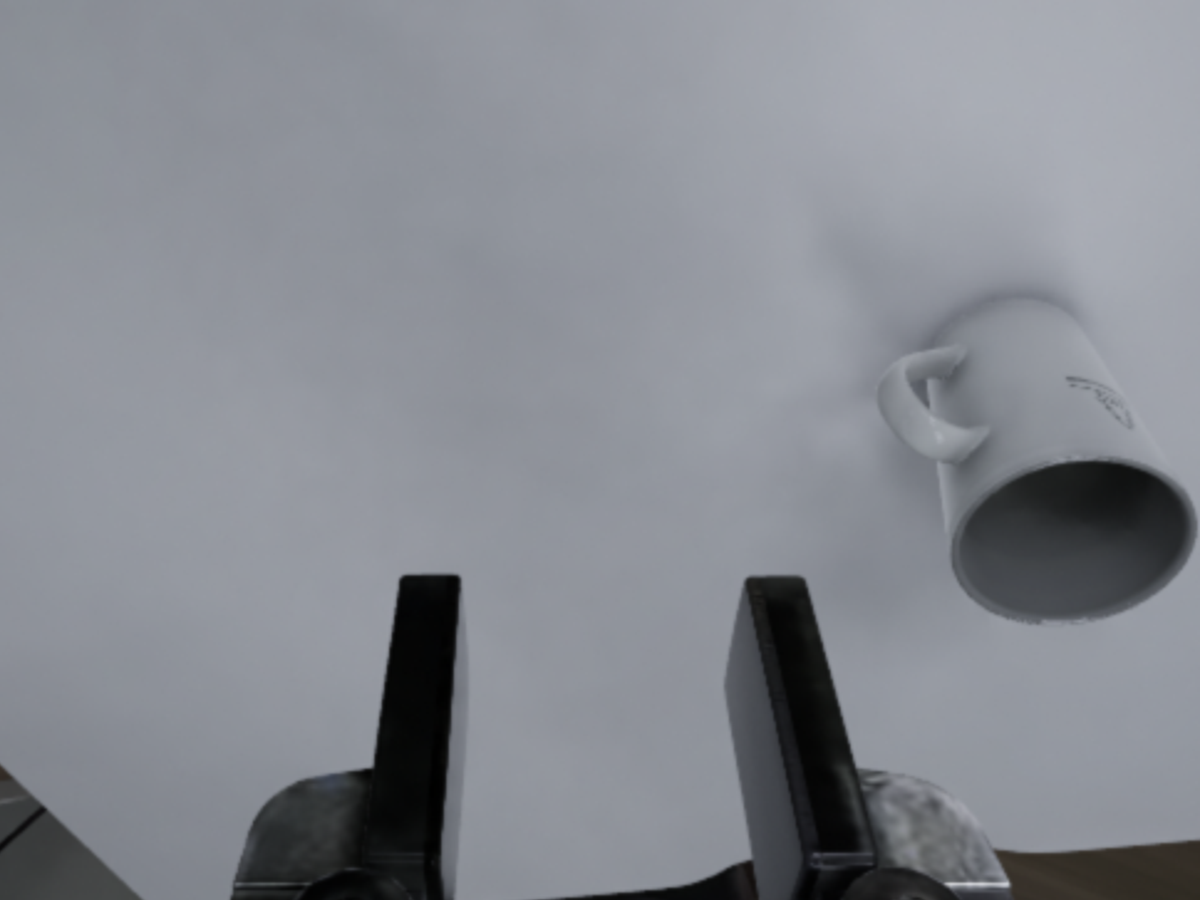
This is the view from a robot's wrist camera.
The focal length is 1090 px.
the white cup_width: 84 mm
the white cup length: 140 mm
depth of the white cup: 462 mm
